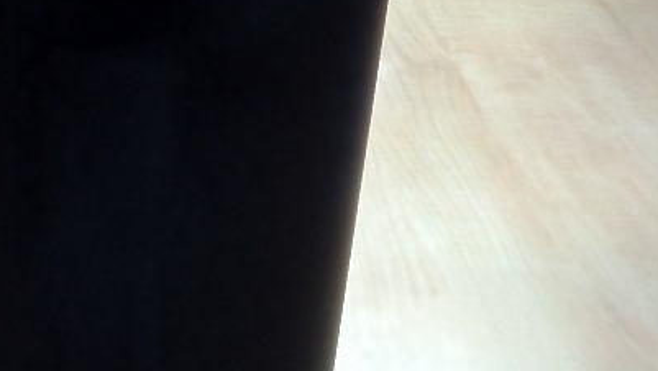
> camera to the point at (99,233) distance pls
12.6 centimeters
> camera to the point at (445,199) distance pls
42.9 centimeters
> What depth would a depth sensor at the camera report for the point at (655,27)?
61.0 centimeters
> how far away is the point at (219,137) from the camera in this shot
12.4 centimeters
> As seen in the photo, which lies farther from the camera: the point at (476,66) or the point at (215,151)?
the point at (476,66)
